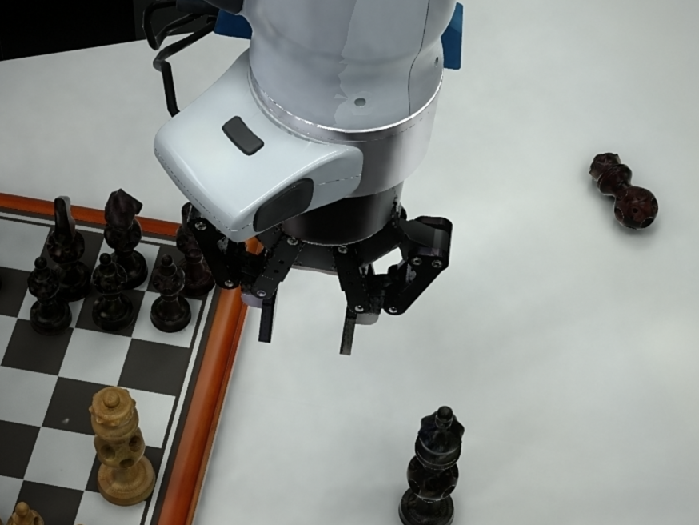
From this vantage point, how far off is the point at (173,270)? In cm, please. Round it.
104 centimetres.
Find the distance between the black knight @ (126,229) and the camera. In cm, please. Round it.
105 centimetres.
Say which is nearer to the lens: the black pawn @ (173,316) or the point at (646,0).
The black pawn @ (173,316).
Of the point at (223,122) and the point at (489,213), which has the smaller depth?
The point at (223,122).
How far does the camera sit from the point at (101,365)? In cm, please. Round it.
106 centimetres.
